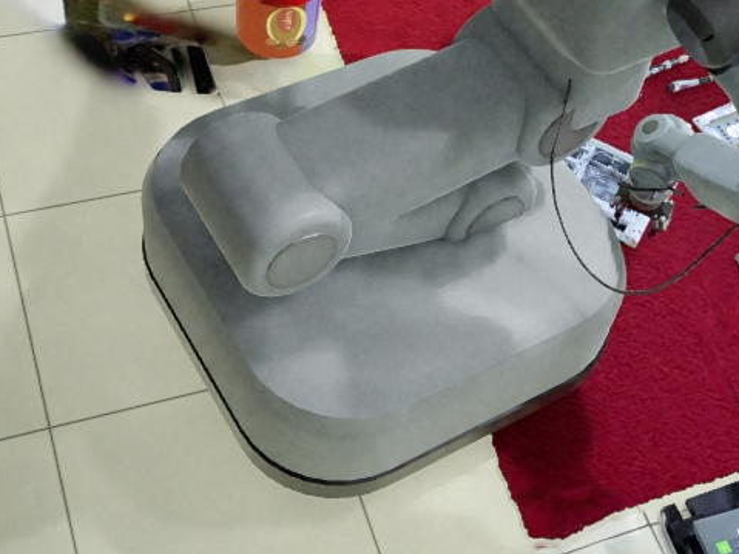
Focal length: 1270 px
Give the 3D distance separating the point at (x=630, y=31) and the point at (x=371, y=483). 2.3 feet
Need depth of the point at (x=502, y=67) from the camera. 5.4 feet
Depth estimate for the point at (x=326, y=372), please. 5.3 feet
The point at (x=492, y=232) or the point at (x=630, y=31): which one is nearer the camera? The point at (x=630, y=31)
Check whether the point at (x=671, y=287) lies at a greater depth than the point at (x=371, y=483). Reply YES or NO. YES
